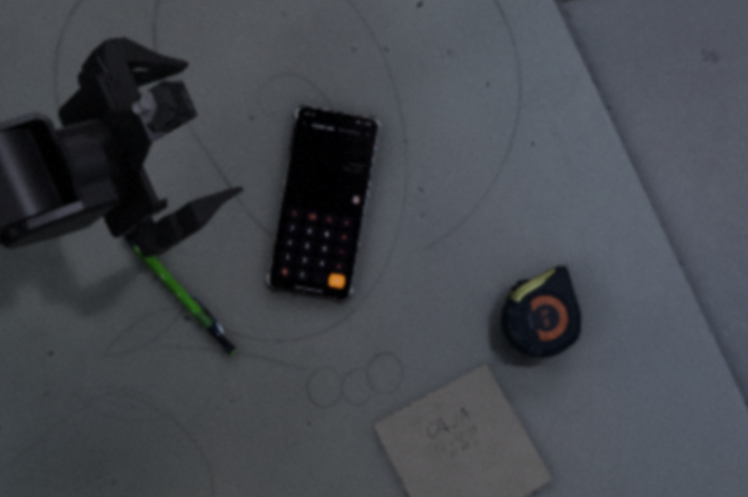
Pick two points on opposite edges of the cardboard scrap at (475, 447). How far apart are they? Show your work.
True size ~ 11.6 cm
Edges: (404, 487), (520, 423)
Size in pixels = sqrt((520 - 404)**2 + (487 - 423)**2) = 132 px
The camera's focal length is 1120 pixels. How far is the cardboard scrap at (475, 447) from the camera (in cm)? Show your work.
Distance from the camera = focal length * true size / size in pixels = 1120 * 11.6 / 132 = 98.4 cm
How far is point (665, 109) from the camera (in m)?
1.005
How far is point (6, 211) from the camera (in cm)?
72.5
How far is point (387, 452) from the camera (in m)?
0.973
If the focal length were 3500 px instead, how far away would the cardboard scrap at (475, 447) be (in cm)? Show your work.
Distance from the camera = focal length * true size / size in pixels = 3500 * 11.6 / 132 = 307.6 cm
